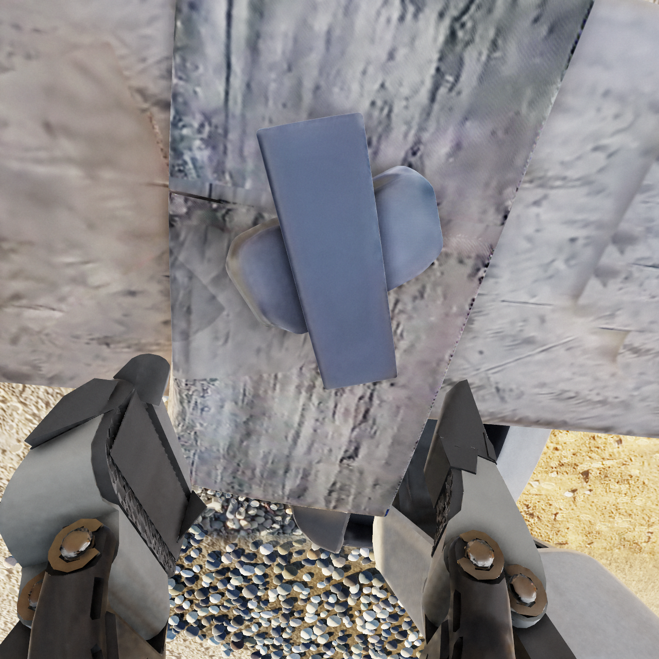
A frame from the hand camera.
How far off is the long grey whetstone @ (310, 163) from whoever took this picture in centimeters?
18.9 centimetres.

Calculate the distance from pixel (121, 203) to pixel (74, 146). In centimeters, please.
3.9 centimetres.

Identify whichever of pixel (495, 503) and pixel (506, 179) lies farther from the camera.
Pixel (506, 179).

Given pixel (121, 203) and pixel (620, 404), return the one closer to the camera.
Pixel (121, 203).

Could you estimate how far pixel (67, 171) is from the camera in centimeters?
25.5 centimetres.

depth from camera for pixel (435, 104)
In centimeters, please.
21.8 centimetres.

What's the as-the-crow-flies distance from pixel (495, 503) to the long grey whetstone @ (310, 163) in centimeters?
15.9 centimetres.

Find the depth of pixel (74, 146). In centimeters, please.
24.9 centimetres.

